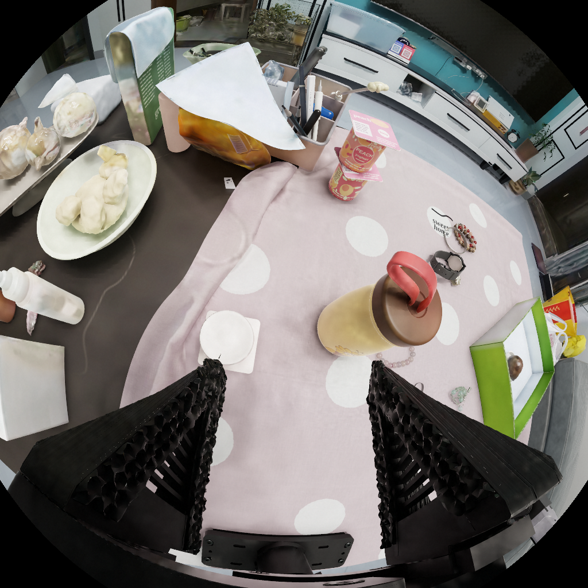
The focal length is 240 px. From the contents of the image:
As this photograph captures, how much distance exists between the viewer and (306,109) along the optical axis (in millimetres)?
281

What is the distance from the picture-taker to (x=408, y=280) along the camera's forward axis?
0.142 meters

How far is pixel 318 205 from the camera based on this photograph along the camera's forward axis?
336 mm

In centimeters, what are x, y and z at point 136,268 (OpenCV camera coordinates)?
(-19.5, -3.2, 25.3)

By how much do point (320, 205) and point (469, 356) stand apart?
0.365 m

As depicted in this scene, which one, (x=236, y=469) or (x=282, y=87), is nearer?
(x=236, y=469)

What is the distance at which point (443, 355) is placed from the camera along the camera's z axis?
321mm

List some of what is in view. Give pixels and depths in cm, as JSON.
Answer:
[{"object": "green open box", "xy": [530, 334], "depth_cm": 38.5}, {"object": "cream-coloured lumpy food", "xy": [111, 182], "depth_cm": 20.0}, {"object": "white paper sheet", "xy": [207, 93], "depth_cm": 21.8}, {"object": "yoghurt cup", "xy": [239, 335], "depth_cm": 20.2}]

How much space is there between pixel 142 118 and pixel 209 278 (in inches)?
11.10

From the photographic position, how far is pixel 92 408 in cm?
19.4

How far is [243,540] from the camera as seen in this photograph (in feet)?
0.571

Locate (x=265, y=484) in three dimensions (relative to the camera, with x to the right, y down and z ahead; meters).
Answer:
(-0.034, 0.225, 0.220)

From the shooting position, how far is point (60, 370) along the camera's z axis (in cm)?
18.4

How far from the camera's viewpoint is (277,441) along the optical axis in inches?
9.41

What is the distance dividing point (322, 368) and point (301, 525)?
0.224m

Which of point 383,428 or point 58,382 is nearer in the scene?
point 383,428

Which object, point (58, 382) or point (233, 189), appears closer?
point (58, 382)

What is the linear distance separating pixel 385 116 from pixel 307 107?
150.3 centimetres
